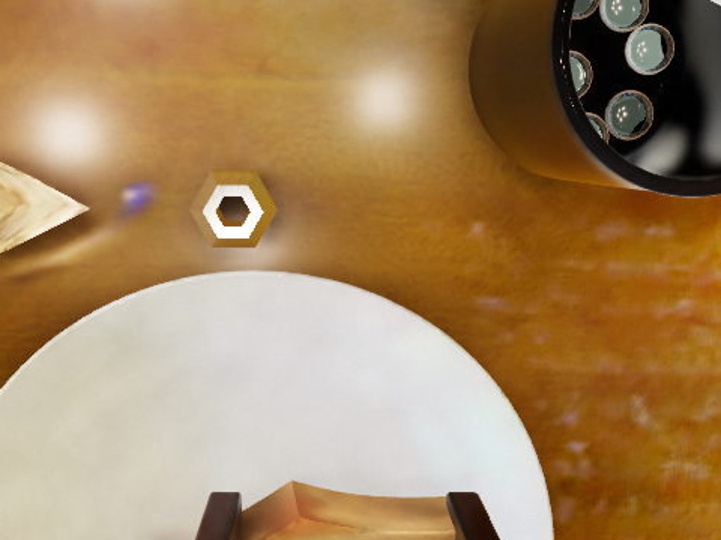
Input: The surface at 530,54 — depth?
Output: 24.1cm.
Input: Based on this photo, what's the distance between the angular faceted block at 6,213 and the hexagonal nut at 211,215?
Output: 7.2cm.
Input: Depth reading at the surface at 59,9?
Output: 29.6cm.
